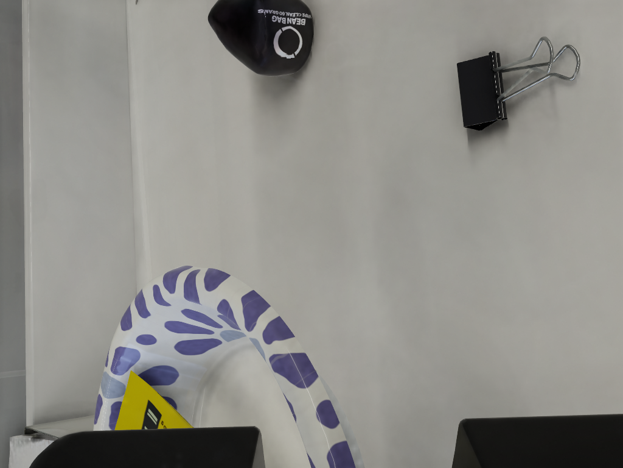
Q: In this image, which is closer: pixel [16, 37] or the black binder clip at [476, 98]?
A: the black binder clip at [476, 98]
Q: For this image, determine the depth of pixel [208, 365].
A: approximately 22.9 cm
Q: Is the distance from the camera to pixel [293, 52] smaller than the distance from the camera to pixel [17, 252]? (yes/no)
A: yes
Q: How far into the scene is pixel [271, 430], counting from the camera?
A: approximately 20.4 cm
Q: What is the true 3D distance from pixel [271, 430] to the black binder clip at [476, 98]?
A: approximately 18.1 cm
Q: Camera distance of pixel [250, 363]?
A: approximately 21.6 cm
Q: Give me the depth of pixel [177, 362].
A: approximately 22.7 cm
